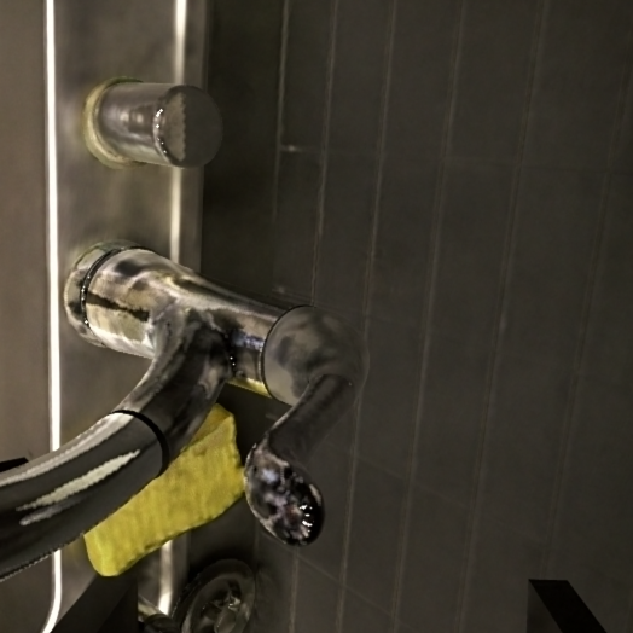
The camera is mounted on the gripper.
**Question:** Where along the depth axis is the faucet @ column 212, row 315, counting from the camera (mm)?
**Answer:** It's about 316 millimeters away.

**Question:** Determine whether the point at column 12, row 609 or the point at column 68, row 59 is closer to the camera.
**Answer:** The point at column 68, row 59 is the nearer one.

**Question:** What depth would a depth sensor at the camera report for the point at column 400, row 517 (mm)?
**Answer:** Close to 432 millimeters.

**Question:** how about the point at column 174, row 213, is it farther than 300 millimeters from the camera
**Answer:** Yes

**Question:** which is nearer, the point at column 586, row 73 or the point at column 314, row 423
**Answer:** That's the point at column 314, row 423.

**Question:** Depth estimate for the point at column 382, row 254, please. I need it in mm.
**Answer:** Depth: 421 millimeters.

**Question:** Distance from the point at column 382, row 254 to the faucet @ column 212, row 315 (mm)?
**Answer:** Looks like 142 millimeters.

